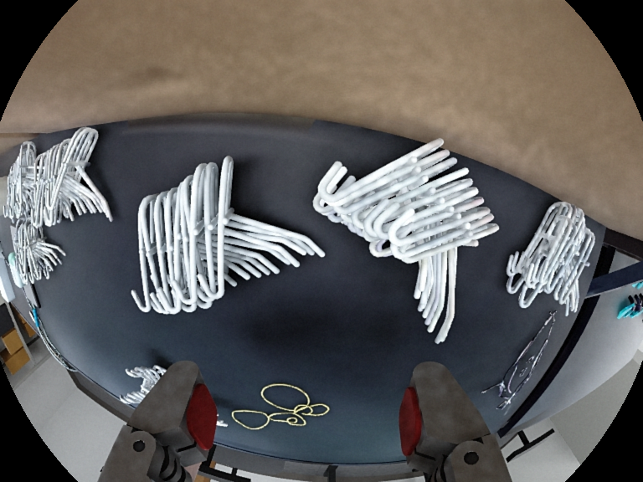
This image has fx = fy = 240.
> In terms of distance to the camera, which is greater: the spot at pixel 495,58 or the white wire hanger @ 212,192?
The white wire hanger @ 212,192
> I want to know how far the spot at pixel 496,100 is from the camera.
4.8 centimeters
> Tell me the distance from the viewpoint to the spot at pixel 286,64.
6.0 centimeters
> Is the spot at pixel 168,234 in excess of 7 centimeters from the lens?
Yes
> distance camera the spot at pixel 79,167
11.1 centimeters
